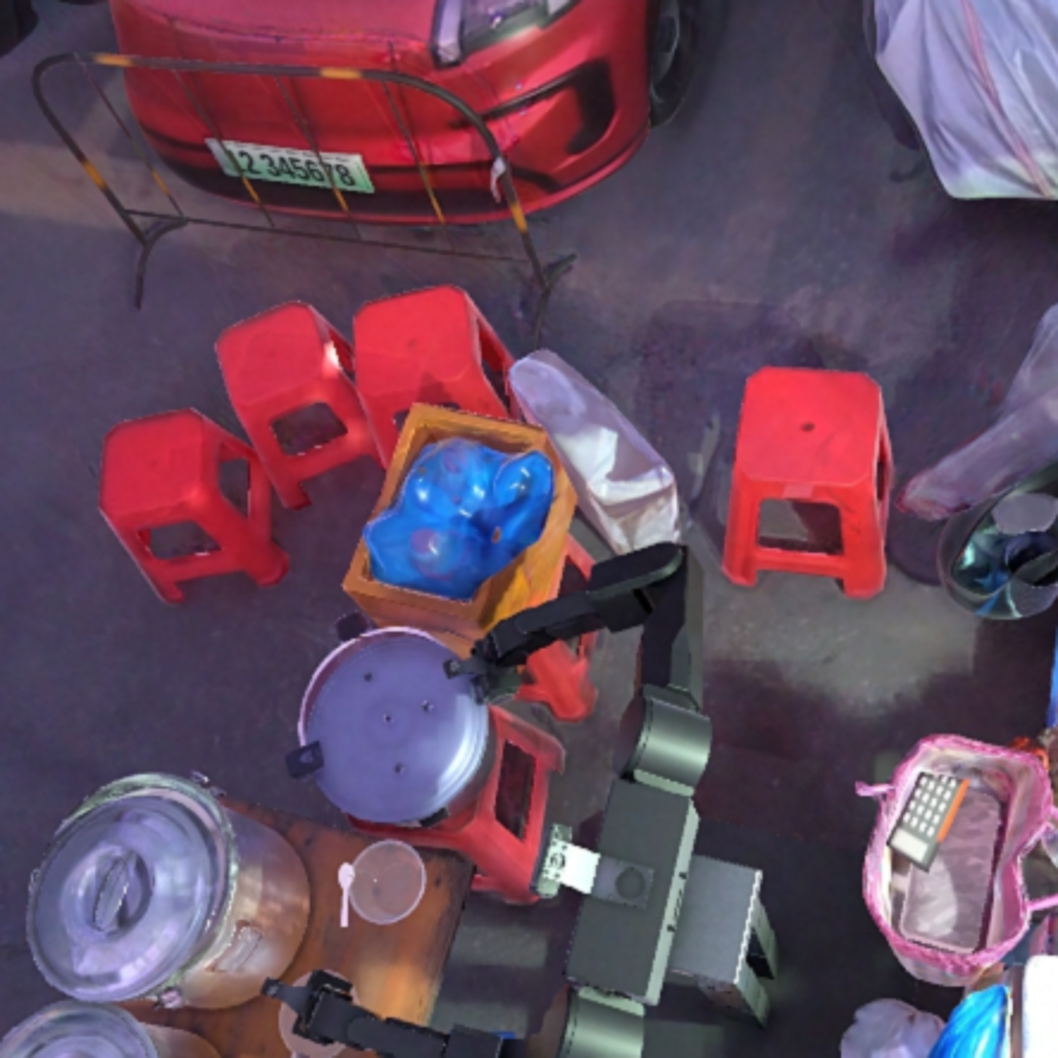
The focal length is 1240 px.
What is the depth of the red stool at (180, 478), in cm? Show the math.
Physical span ≈ 46.3 cm
Opposite edges: (166, 412), (203, 578)
Apparent span = √((203 - 166)² + (578 - 412)²) = 170 px
Depth = focal length · physical span / apparent span = 1240 · 46.3 / 170 = 337.7 cm
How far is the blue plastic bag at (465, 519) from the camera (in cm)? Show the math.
Physical span ≈ 30.9 cm
Opposite edges: (390, 504), (540, 534)
Apparent span = √((540 - 390)² + (534 - 504)²) = 153 px
Depth = focal length · physical span / apparent span = 1240 · 30.9 / 153 = 250.4 cm
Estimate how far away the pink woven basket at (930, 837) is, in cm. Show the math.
Physical span ≈ 33.0 cm
Opposite edges: (867, 909), (1052, 797)
Apparent span = √((1052 - 867)² + (909 - 797)²) = 216 px
Depth = focal length · physical span / apparent span = 1240 · 33.0 / 216 = 189.4 cm
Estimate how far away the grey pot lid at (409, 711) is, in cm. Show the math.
Physical span ≈ 35.3 cm
Opposite edges: (348, 812), (449, 648)
Apparent span = √((449 - 348)² + (812 - 648)²) = 193 px
Depth = focal length · physical span / apparent span = 1240 · 35.3 / 193 = 226.8 cm
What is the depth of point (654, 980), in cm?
159.9
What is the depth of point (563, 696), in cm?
292.8
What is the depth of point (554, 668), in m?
2.827
